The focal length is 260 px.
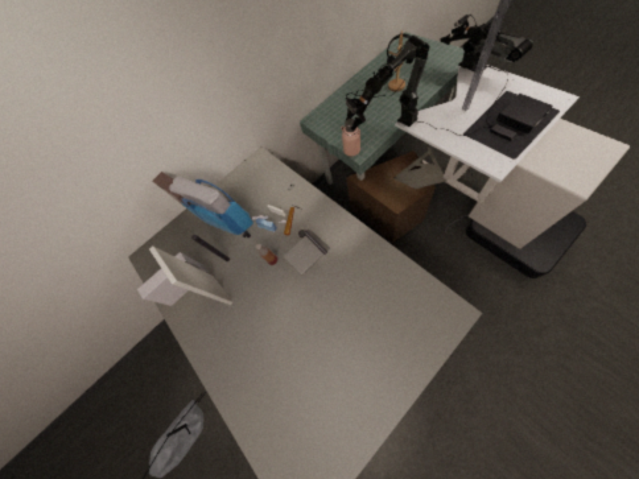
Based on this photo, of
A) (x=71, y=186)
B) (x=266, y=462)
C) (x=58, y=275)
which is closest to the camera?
(x=266, y=462)

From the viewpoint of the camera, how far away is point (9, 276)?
119.1cm

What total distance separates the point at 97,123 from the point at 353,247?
4.031 ft

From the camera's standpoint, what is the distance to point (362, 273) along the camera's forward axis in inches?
48.58

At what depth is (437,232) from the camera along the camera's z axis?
2.057 meters

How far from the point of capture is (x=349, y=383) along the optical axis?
1.068 metres

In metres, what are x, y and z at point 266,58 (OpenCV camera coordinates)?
(-0.287, -0.982, 1.349)

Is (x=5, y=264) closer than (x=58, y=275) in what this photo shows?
Yes

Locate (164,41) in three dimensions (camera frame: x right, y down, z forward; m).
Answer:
(-0.636, -0.819, 1.029)

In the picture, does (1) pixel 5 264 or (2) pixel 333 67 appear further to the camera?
(2) pixel 333 67

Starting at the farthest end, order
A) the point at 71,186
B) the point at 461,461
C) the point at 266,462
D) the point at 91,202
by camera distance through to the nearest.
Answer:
the point at 461,461
the point at 91,202
the point at 71,186
the point at 266,462

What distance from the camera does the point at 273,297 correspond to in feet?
4.168

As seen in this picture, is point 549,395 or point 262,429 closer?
point 262,429

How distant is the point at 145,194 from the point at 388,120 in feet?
4.938

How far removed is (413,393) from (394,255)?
1.849ft

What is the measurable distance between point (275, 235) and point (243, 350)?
1.884 feet

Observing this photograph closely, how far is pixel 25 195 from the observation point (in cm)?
104.7

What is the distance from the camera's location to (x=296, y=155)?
199.3 cm

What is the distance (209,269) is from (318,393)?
2.679ft

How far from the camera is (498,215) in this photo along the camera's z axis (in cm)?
166.7

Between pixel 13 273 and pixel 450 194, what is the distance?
8.993 ft

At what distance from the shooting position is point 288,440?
1.034 meters

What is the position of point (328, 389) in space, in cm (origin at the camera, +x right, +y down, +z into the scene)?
(3.6, 60.3, 107.4)
